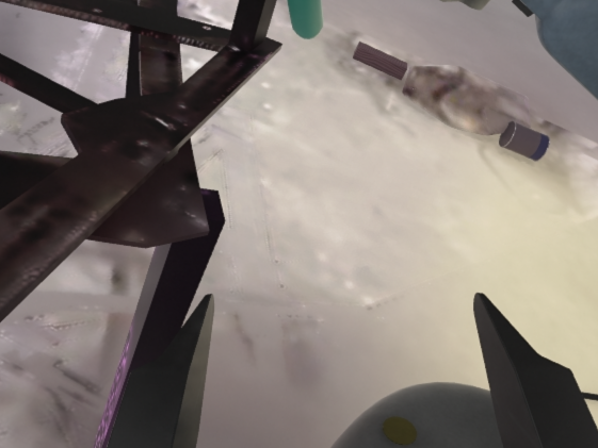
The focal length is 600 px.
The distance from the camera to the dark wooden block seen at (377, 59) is 1.910m.
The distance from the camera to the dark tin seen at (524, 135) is 1.812m.
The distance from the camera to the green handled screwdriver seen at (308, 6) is 0.383m.
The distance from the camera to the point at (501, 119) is 1.850m.
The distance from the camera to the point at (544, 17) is 0.518m.
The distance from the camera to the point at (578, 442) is 0.113m.
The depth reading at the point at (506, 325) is 0.144m.
